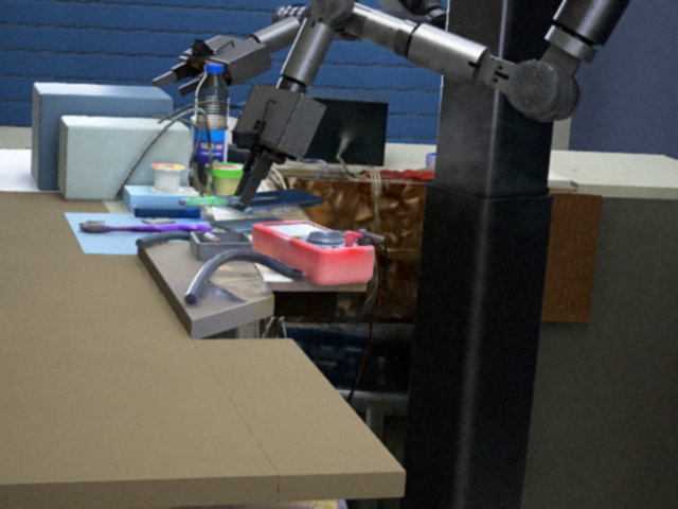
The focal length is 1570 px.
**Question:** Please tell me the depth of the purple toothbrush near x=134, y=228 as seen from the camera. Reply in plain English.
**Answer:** That's 7.0 ft.

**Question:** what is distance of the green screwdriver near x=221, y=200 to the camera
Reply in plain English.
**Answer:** 7.2 ft or so.

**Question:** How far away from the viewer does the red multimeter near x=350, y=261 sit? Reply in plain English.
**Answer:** Looks like 6.3 ft.

